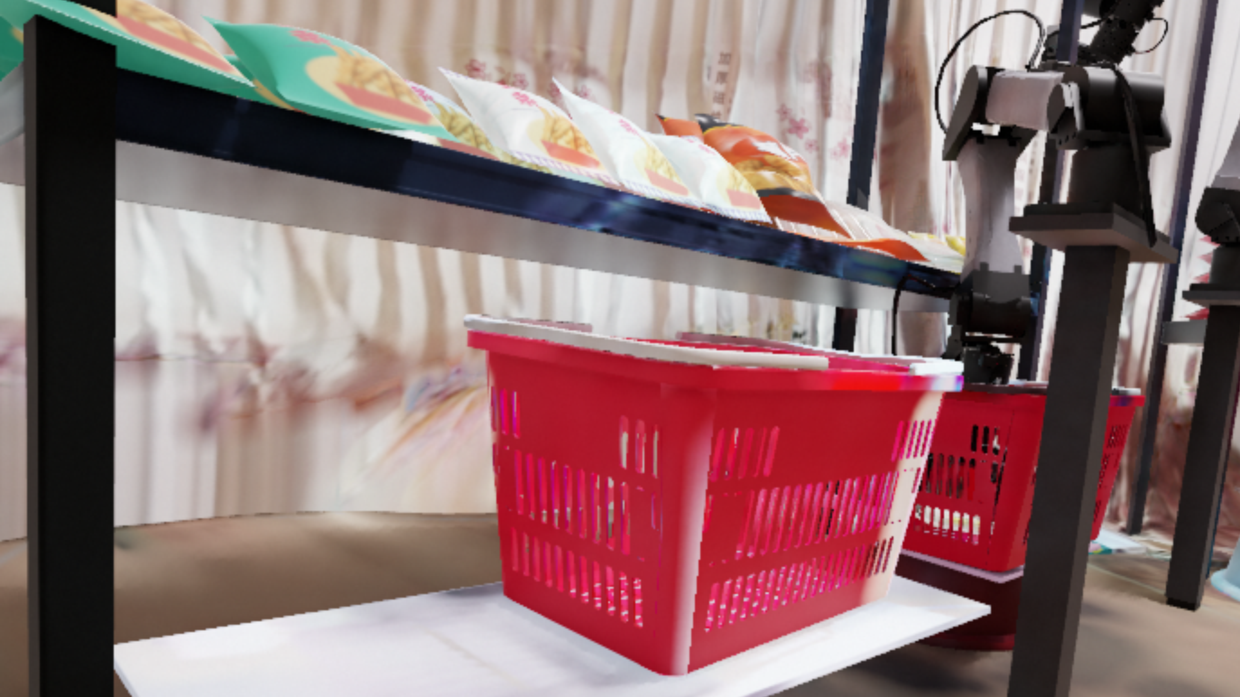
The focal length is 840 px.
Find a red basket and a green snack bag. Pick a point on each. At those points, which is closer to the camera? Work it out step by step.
Red basket: at (814, 401), depth ≈ 55.7 cm
Green snack bag: at (305, 78), depth ≈ 45.1 cm
Comparison: 45.1 < 55.7
Closer: green snack bag
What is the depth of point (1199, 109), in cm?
169.4
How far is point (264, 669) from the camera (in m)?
0.47
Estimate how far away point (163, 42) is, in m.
0.41
